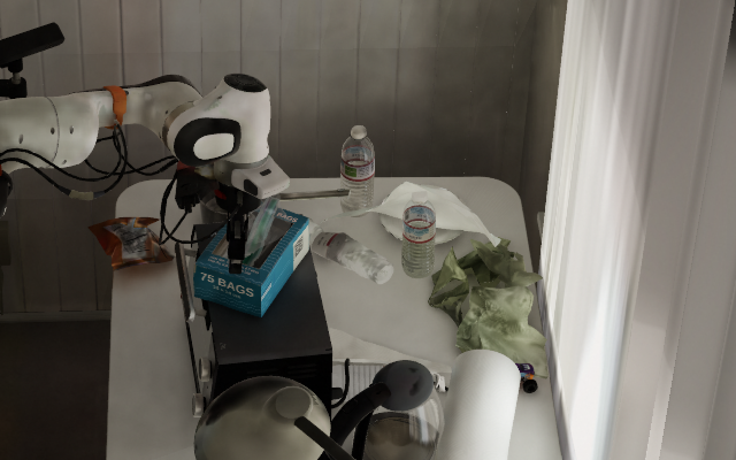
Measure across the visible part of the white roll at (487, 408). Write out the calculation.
Physical size ~ 11.9 cm
Opposite edges: (446, 402), (513, 413)
Size in the image = sqrt((513 - 446)**2 + (413 - 402)**2) = 68 px
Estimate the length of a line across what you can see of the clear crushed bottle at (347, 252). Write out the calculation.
Physical size ~ 5.4 cm
Opposite edges: (341, 265), (354, 240)
Size in the image = sqrt((354 - 341)**2 + (265 - 240)**2) = 28 px
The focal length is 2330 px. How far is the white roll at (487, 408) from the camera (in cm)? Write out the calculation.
Depth = focal length * physical size / size in the image = 2330 * 11.9 / 68 = 407.8 cm
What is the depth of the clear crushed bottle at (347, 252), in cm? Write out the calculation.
Depth = focal length * physical size / size in the image = 2330 * 5.4 / 28 = 449.4 cm
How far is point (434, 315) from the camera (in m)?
4.322
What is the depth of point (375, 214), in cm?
453.0
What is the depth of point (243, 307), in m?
4.007
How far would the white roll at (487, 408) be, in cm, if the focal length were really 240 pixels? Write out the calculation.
Depth = focal length * physical size / size in the image = 240 * 11.9 / 68 = 42.0 cm
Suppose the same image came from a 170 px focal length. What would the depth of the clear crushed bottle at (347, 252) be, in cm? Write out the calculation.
Depth = focal length * physical size / size in the image = 170 * 5.4 / 28 = 32.8 cm
